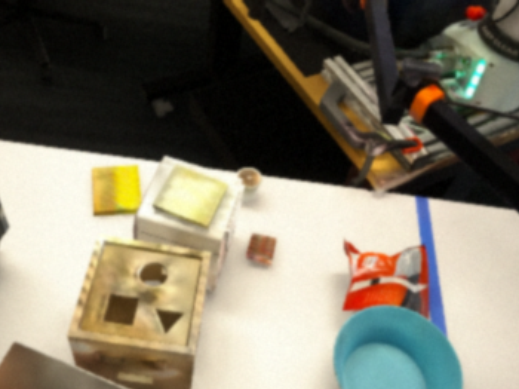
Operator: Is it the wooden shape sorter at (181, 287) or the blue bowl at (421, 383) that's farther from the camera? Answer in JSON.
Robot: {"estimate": "blue bowl"}
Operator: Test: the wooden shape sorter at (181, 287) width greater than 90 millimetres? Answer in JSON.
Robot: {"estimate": true}
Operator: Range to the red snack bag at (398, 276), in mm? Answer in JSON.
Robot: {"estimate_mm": 825}
